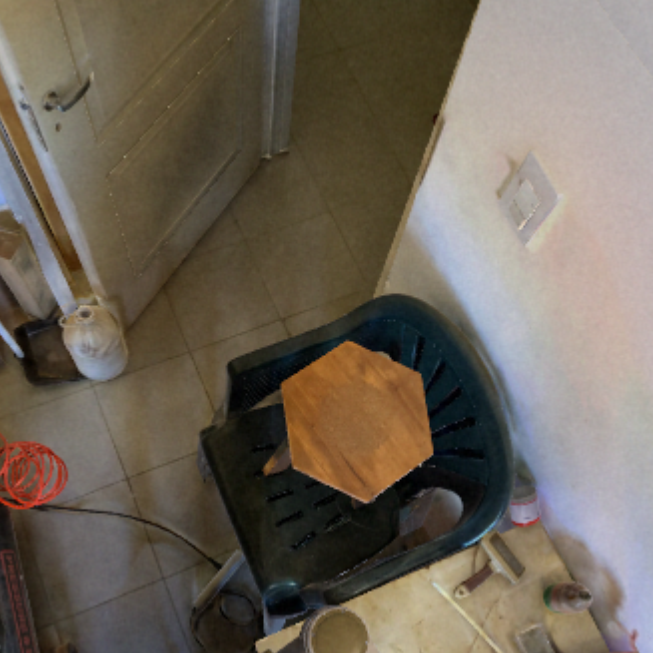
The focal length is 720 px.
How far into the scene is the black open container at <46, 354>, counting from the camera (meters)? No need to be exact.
2.2 m
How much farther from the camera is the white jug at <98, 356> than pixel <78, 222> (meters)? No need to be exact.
0.3 m
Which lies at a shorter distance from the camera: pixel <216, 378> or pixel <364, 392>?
pixel <364, 392>
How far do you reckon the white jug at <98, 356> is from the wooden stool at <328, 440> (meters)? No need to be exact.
1.1 m
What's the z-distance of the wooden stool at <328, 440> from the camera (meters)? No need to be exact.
1.2 m
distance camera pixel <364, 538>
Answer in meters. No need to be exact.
1.5 m
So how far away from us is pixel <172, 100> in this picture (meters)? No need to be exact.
1.8 m
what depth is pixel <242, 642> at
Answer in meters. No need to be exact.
1.9 m
